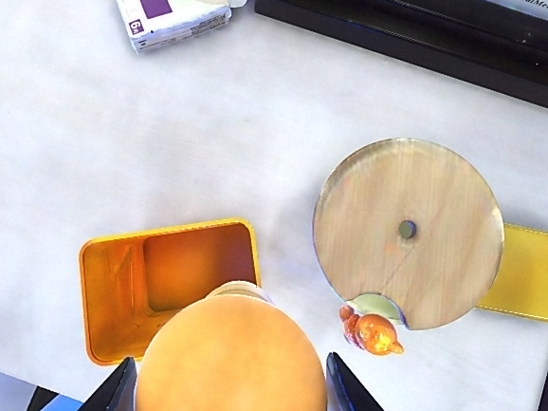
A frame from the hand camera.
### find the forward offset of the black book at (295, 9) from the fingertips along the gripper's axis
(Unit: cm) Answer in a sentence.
Projected onto the approach axis, the distance from the fingertips to the black book at (295, 9) comes to 25.1 centimeters.

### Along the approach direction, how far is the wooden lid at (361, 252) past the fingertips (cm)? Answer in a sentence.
The fingertips would draw level with the wooden lid at (361, 252) after a forward move of 11.6 centimeters.

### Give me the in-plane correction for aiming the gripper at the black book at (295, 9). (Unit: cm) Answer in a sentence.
The planar move that aligns the end effector with the black book at (295, 9) is 4.1 centimeters to the right and 8.4 centimeters up.

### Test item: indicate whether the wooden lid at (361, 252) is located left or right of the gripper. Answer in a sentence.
Compared with the jaws, the wooden lid at (361, 252) is off to the right.

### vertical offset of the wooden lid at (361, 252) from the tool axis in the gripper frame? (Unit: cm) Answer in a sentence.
In gripper coordinates, the vertical correction needed to align with the wooden lid at (361, 252) is 3.9 centimeters down.

